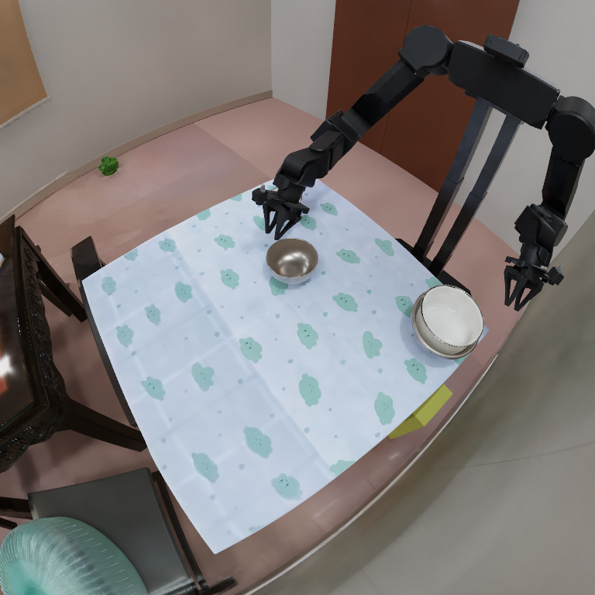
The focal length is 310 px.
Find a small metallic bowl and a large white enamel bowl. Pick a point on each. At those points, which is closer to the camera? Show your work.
Small metallic bowl: pixel (285, 259), depth ≈ 80.9 cm
Large white enamel bowl: pixel (458, 324), depth ≈ 68.9 cm
Compare the depths: 68.9 < 80.9
Closer to the camera: large white enamel bowl
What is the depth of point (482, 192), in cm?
80.1
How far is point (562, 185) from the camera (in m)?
0.529
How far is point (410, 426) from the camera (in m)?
1.060
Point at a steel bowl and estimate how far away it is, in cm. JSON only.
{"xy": [467, 351], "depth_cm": 61.3}
